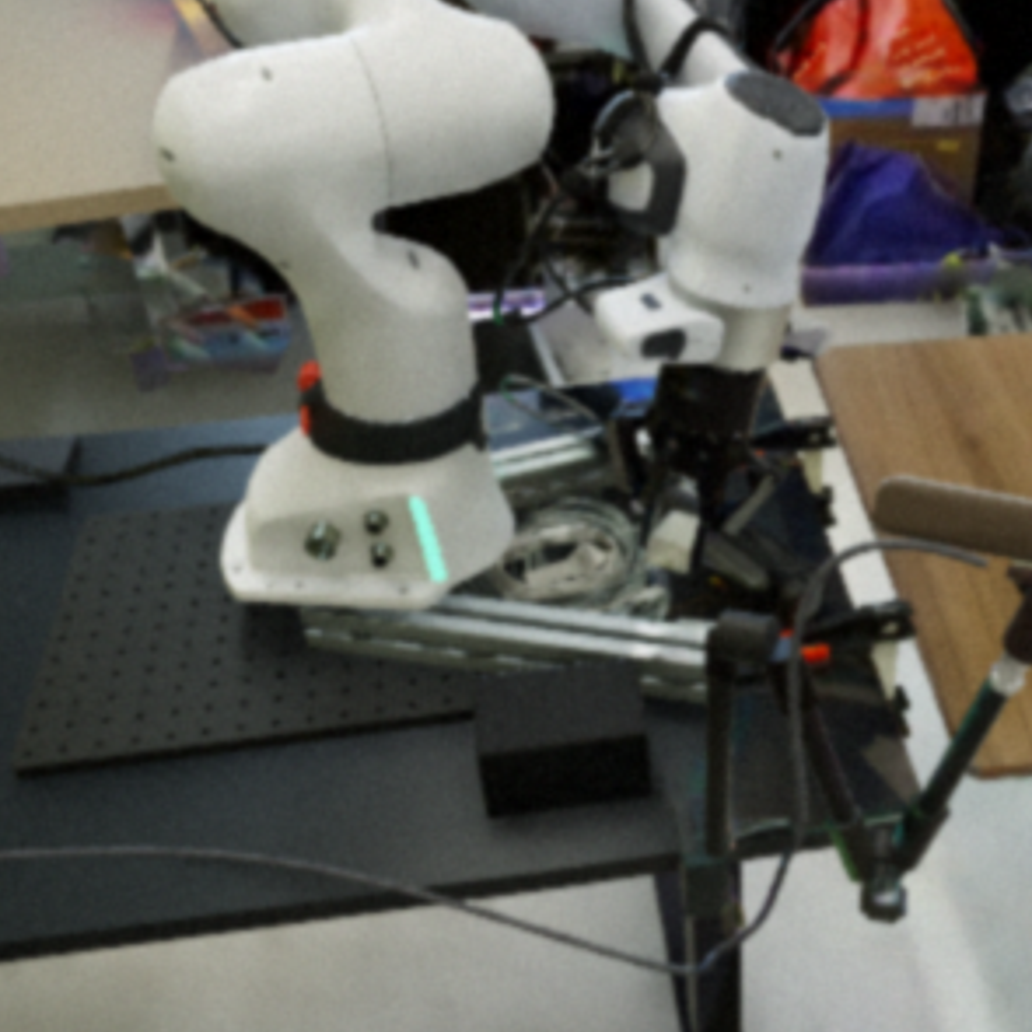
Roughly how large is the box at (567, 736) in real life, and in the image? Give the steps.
Real size ≈ 11.4 cm
Endpoints: (475, 749), (646, 725)
Size in pixels = √((646 − 475)² + (749 − 725)²) = 173 px
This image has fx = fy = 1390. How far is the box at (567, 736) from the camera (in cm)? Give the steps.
Depth = focal length × real size / size in pixels = 1390 × 11.4 / 173 = 91.6 cm
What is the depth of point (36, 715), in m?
1.029
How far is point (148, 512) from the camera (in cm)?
122.3
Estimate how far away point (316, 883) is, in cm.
92.0
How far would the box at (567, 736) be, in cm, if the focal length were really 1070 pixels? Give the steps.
Depth = focal length × real size / size in pixels = 1070 × 11.4 / 173 = 70.5 cm
